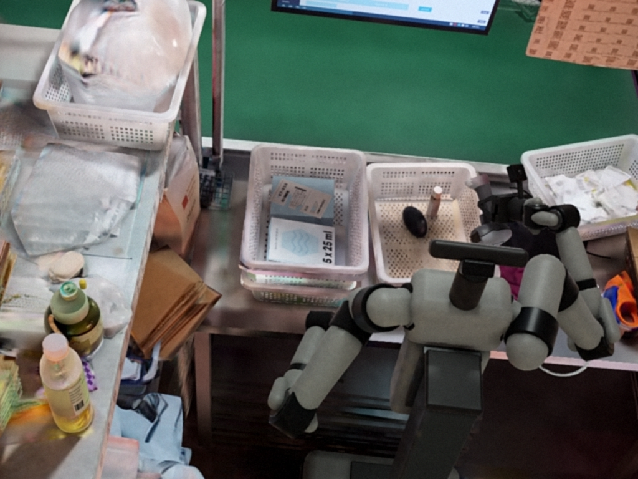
* **depth at the whitish packaging near (101, 183):** 1.9 meters
* **farther item, point (334, 405) vs point (467, 243):** point (334, 405)
* **the white scrap basket near (534, 186) distance to camera:** 2.6 meters
* **point (151, 362) depth:** 2.2 meters
* **distance camera to point (362, 67):** 3.0 meters
* **farther item, point (385, 393) vs point (187, 165):** point (385, 393)
* **range to point (435, 259):** 2.4 meters
* **Euclidean the white scrap basket near (534, 186)–point (187, 165):** 1.0 meters
